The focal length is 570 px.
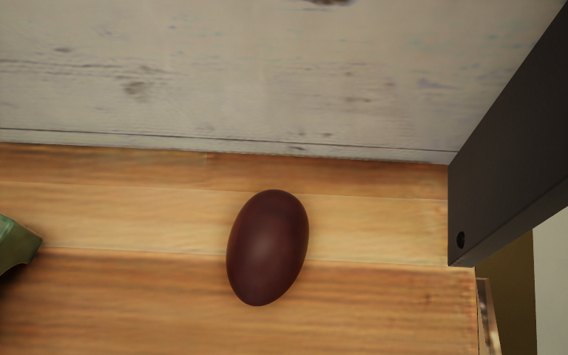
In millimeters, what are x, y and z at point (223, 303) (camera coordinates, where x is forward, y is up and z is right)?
(226, -50, -24)

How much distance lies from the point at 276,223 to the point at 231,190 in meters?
0.032

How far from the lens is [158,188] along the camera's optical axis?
9.59 inches

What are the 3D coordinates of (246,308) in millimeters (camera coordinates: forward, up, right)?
(226, -52, -15)

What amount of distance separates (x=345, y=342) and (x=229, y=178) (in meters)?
0.083

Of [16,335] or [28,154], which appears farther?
[28,154]

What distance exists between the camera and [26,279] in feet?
0.757

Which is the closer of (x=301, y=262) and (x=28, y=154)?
(x=301, y=262)

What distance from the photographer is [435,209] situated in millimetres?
239

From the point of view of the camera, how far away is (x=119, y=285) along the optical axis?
229mm

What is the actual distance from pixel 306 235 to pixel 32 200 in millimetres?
119

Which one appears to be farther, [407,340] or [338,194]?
[338,194]

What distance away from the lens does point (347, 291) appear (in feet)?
0.746

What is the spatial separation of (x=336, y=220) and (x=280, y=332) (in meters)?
0.051

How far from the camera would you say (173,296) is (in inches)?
8.96

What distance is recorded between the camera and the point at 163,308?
0.226 meters

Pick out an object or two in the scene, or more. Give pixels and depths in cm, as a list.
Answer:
- dark red egg (278, 257): 21.9 cm

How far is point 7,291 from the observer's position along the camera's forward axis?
0.229 meters
